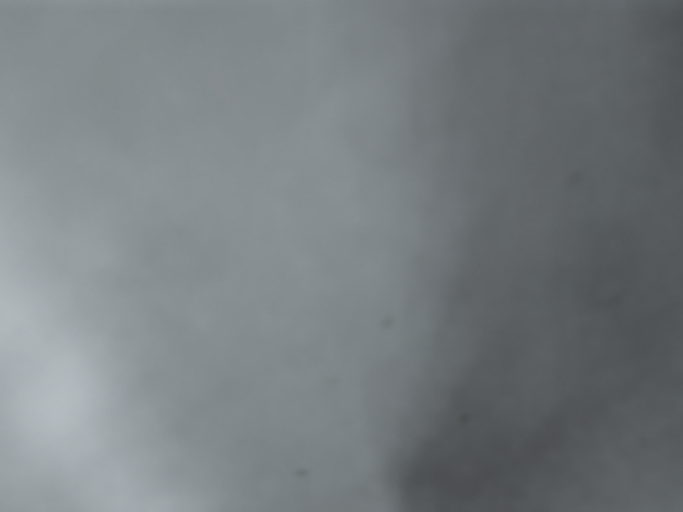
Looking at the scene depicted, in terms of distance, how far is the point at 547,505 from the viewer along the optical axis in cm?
10.3

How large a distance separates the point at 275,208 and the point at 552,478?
0.157 feet

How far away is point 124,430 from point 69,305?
0.018 meters

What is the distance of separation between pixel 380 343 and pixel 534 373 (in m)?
0.017

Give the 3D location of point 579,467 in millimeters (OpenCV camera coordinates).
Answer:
(28, 25, 99)

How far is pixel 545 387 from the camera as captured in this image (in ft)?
0.304

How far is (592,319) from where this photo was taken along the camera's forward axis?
0.088 metres

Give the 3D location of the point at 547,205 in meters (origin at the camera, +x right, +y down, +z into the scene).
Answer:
(0.019, -0.005, 0.081)

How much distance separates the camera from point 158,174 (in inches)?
3.07

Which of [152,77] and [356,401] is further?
[356,401]

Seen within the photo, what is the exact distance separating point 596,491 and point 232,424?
0.144ft

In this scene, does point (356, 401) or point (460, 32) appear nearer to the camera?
point (460, 32)

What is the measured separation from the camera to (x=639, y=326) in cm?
8.8

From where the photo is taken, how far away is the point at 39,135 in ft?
0.248

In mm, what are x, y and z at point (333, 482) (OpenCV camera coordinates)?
(-1, 27, 100)

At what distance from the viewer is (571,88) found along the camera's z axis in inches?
2.93

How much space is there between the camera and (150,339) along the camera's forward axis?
8.8 cm

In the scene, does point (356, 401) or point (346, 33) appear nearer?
point (346, 33)

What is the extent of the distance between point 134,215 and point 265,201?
0.013 metres

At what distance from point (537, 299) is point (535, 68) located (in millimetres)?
24

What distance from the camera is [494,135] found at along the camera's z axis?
0.077 meters
